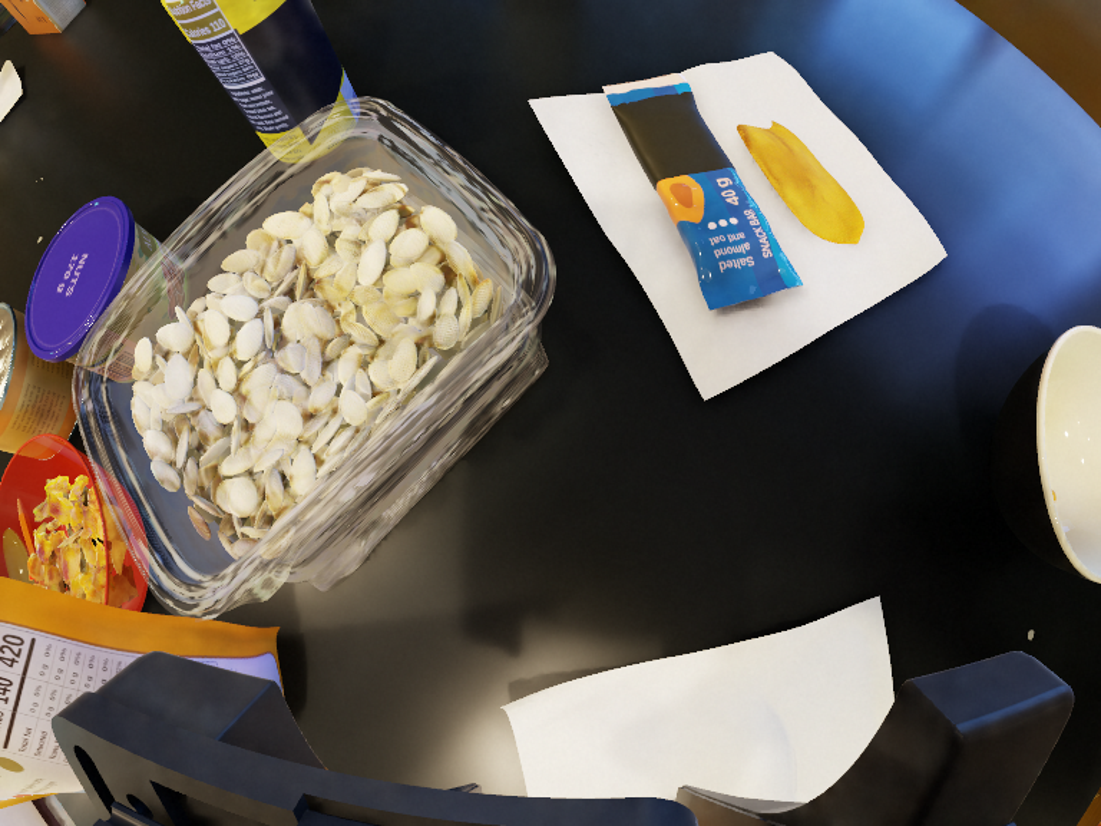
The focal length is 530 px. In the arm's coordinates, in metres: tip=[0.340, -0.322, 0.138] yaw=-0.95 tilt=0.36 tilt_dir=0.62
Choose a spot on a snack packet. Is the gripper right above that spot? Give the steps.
Snack packet: pixel (675, 135)
Spot straight below the gripper: (579, 728)
Offset right in the picture ≈ 0.047 m
Offset up in the picture ≈ 0.260 m
Picture right, in the arm's axes = (cos(yaw), sin(yaw)) = (cos(-0.95), sin(-0.95)) = (0.582, -0.813)
Picture up, in the arm's axes = (-sin(yaw), cos(yaw)) = (0.813, 0.582)
Move = offset right * picture right + offset up * picture up = 0.047 * (0.582, -0.813) + 0.260 * (0.813, 0.582) = (0.239, 0.113) m
New position = tip + move = (0.340, -0.322) + (0.239, 0.113) = (0.579, -0.209) m
Length of the move = sqrt(0.239^2 + 0.113^2) = 0.264 m
Lined up (within 0.02 m)? 0.264 >= 0.02, so no
